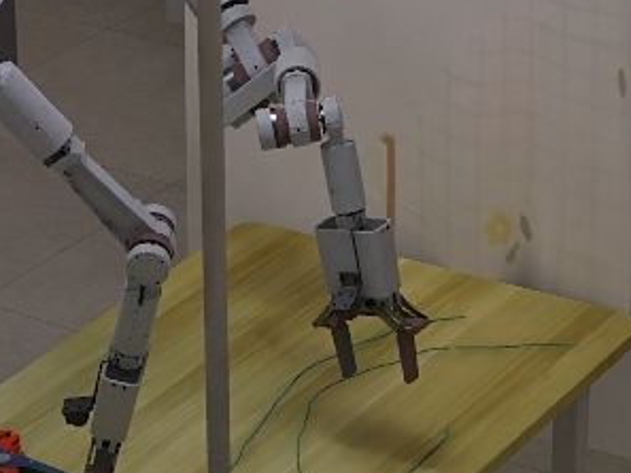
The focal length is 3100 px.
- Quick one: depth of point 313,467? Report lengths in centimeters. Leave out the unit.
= 358
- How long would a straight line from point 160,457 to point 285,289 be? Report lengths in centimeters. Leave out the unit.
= 46
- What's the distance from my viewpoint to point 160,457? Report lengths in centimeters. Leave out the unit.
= 360
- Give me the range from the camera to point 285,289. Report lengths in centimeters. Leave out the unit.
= 399
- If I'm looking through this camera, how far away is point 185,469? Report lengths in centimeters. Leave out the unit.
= 357
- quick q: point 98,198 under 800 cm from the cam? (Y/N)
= Y
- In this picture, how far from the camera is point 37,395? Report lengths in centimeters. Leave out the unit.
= 374
